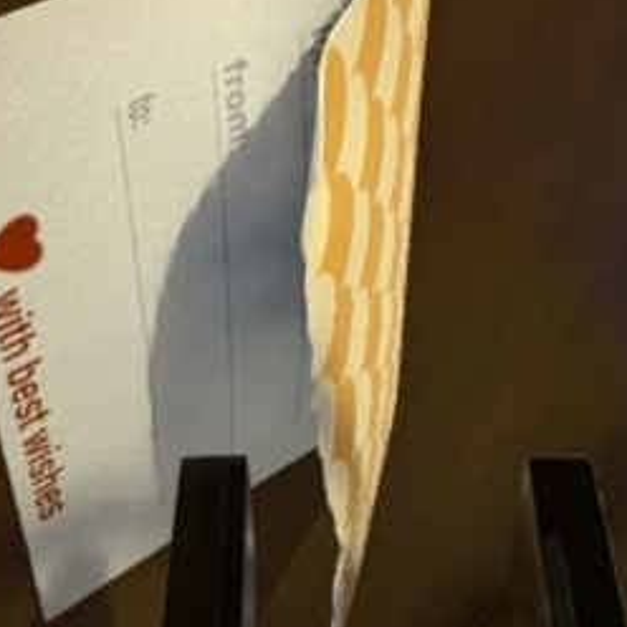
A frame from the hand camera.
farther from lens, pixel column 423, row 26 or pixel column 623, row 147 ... pixel column 623, row 147
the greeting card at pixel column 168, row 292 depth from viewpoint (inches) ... 6
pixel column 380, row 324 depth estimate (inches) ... 6
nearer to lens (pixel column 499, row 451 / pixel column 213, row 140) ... pixel column 213, row 140
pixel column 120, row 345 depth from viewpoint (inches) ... 6
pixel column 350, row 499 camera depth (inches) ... 6
